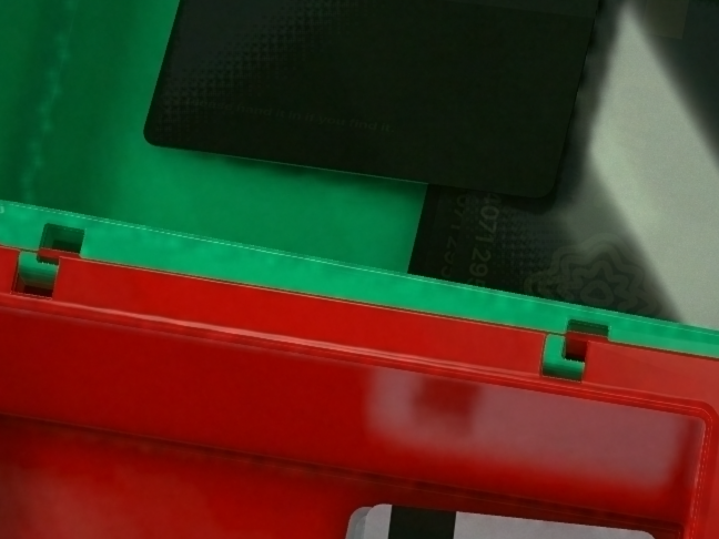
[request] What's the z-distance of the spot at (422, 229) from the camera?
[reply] About 62.6 cm from the camera.
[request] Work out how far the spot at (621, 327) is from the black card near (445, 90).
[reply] approx 9.6 cm
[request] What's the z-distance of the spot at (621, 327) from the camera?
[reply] About 54.9 cm from the camera.
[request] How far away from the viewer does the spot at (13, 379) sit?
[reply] Depth: 60.3 cm.
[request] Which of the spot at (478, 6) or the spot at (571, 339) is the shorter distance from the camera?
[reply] The spot at (571, 339) is closer.
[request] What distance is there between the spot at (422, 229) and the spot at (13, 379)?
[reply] That's roughly 8.4 cm.
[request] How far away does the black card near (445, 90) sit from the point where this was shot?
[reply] Somewhere near 63.0 cm.
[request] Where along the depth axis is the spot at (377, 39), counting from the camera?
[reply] That's 63.8 cm.
